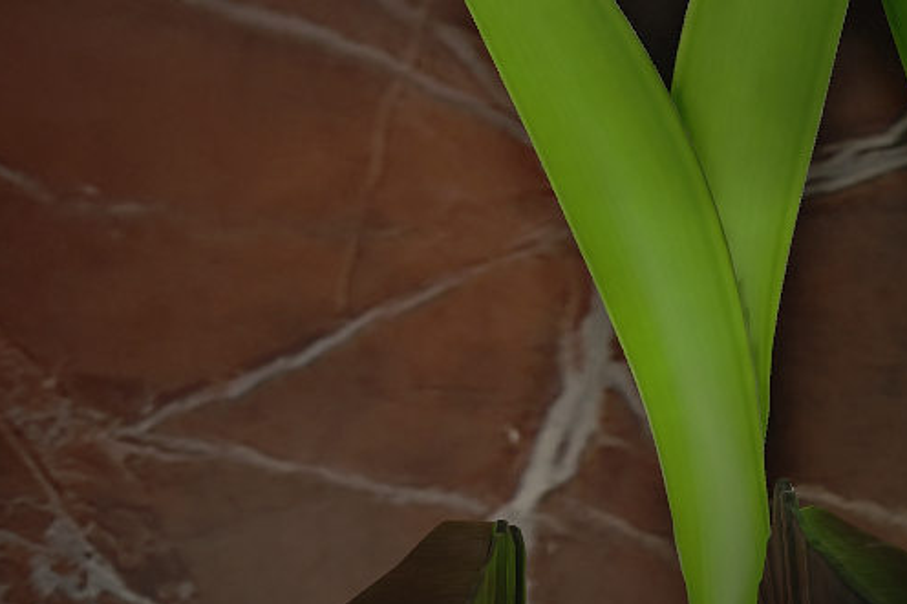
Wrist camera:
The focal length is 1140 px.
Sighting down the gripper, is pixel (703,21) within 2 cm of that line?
nope
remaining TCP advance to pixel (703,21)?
5.4 cm
